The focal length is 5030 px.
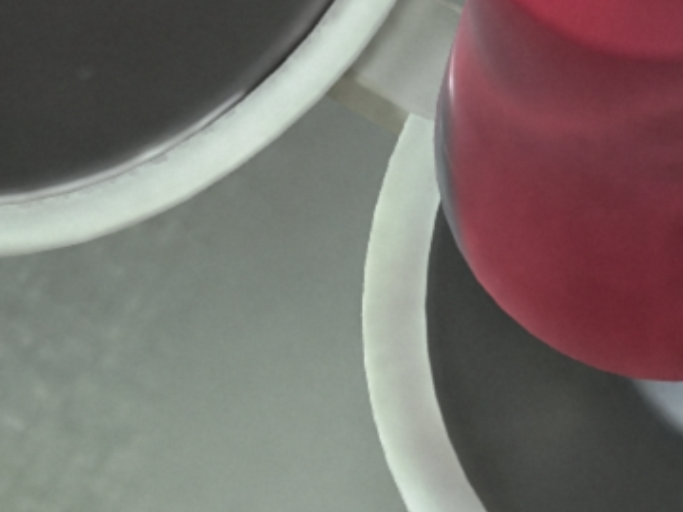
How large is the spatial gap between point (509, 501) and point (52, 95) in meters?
0.078

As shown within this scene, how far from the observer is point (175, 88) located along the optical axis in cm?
62.7

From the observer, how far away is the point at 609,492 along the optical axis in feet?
1.993

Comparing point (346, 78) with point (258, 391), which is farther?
point (258, 391)

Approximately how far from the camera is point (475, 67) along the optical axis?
53.8 centimetres

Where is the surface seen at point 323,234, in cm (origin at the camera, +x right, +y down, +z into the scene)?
(-0.3, -0.3, 78.9)

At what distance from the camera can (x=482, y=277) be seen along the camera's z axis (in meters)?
0.579

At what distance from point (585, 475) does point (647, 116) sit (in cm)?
11.7

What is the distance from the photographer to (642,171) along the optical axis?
0.519 meters

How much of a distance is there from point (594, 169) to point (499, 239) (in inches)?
1.64

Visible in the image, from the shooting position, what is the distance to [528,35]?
0.491 m

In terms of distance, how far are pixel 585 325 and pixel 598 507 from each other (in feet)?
0.150

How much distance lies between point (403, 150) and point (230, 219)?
159 mm

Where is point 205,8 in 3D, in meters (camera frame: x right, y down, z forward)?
(-0.017, -0.031, 0.631)

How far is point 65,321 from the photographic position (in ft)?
2.576

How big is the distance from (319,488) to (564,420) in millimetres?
166

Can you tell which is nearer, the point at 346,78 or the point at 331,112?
the point at 346,78

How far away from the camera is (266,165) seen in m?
0.793

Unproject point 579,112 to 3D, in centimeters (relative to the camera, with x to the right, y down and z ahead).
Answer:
(2.4, -1.4, 50.5)

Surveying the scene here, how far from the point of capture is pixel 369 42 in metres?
0.638
